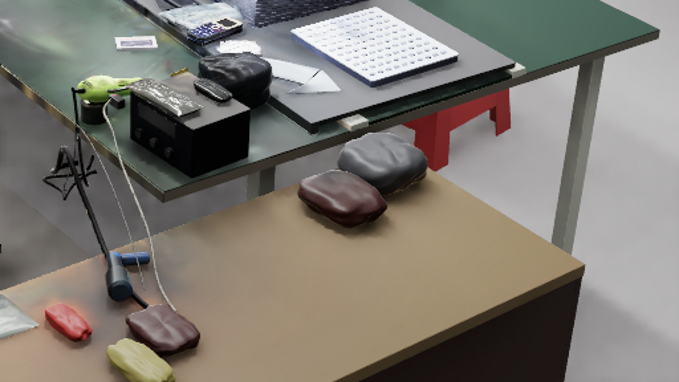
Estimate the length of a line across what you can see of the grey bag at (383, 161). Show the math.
Actual size ≈ 15.2 cm
Endpoints: (350, 141), (417, 182)
Apparent size = sqrt((417 - 350)^2 + (182 - 141)^2) = 79 px
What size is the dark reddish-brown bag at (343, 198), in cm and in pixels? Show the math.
Actual size ≈ 16.1 cm
Endpoints: (306, 178), (379, 217)
Apparent size = sqrt((379 - 306)^2 + (217 - 178)^2) = 83 px
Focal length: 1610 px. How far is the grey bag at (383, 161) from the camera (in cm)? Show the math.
Depth = focal length * actual size / apparent size = 1610 * 15.2 / 79 = 309.8 cm
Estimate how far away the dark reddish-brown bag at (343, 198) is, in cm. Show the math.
Depth = focal length * actual size / apparent size = 1610 * 16.1 / 83 = 312.3 cm
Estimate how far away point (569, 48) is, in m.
3.554
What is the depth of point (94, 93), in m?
3.047
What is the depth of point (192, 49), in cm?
340.7
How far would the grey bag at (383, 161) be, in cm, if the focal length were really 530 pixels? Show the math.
Depth = focal length * actual size / apparent size = 530 * 15.2 / 79 = 102.0 cm
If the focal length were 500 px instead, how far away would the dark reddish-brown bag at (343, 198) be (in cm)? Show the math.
Depth = focal length * actual size / apparent size = 500 * 16.1 / 83 = 97.0 cm
